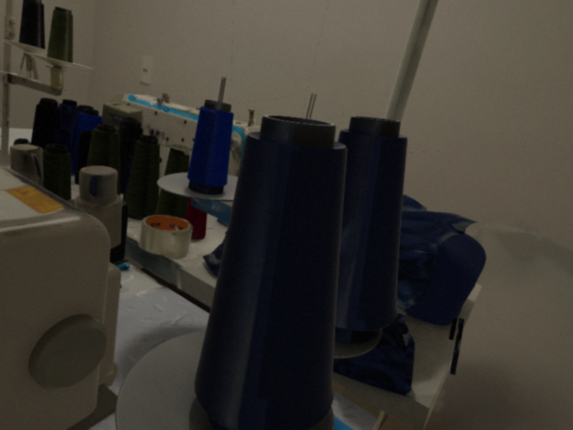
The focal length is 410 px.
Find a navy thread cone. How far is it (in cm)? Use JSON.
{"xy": [283, 168], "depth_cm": 17.9}
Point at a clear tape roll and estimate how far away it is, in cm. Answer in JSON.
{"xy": [157, 240], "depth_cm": 72.2}
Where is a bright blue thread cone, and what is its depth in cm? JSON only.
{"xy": [199, 176], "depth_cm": 52.1}
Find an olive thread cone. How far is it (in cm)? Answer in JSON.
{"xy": [60, 23], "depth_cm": 88.6}
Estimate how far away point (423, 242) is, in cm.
60.0
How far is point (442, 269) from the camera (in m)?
0.678
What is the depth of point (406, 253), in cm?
58.6
